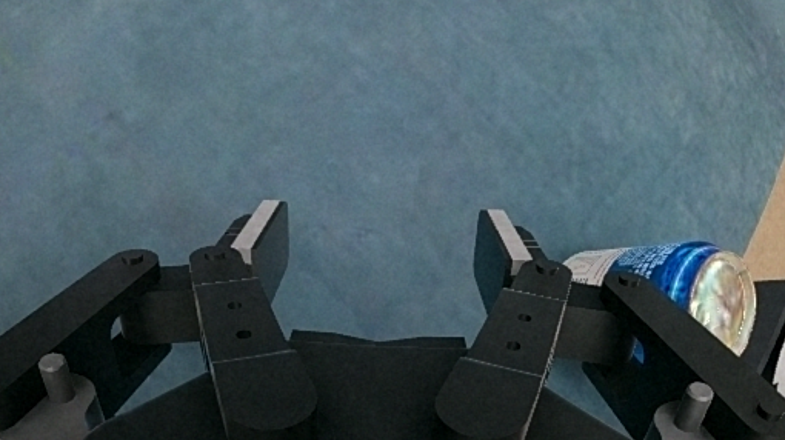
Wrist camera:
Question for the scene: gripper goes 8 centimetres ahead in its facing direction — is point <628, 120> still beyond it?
Yep
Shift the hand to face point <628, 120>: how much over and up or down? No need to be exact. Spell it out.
Right by seventeen centimetres; up by zero centimetres
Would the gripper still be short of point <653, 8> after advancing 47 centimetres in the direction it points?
Nope
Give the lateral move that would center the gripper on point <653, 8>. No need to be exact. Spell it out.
Right by twenty-two centimetres
